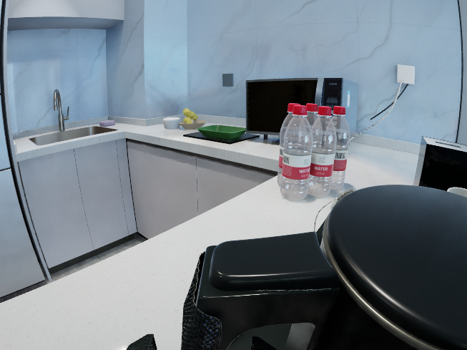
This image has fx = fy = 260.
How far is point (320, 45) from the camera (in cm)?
117.0
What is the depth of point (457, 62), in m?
0.731
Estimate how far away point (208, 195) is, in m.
1.149
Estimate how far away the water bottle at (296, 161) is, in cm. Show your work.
Real size ≈ 17.8 cm
Edge pixels: (293, 199), (300, 115)
Size in the image = √((300 − 293)² + (199 − 115)²) = 84 px
Distance from the camera = focal length × real size ÷ size in the image = 260 × 17.8 ÷ 84 = 55.1 cm
